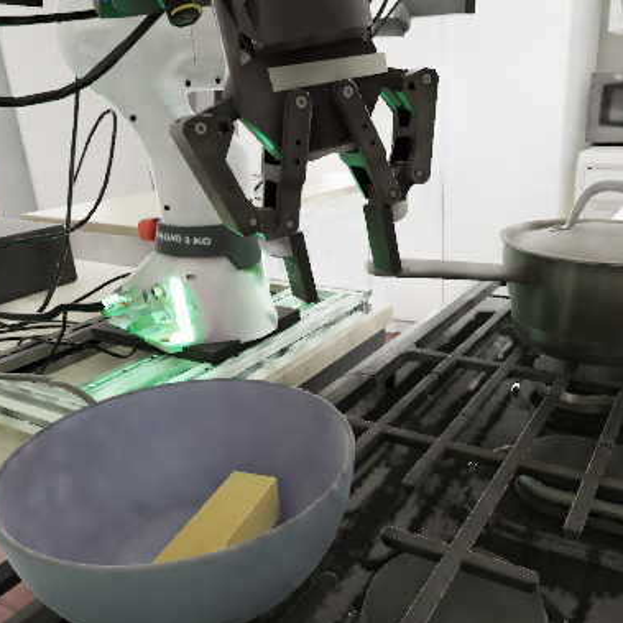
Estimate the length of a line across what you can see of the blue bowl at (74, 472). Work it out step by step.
Physical size ≈ 14.4 cm
Opposite edges: (5, 554), (353, 467)
Apparent size = √((353 − 5)² + (554 − 467)²) = 359 px
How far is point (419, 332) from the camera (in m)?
0.649
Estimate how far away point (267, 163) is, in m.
0.329
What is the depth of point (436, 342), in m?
0.719
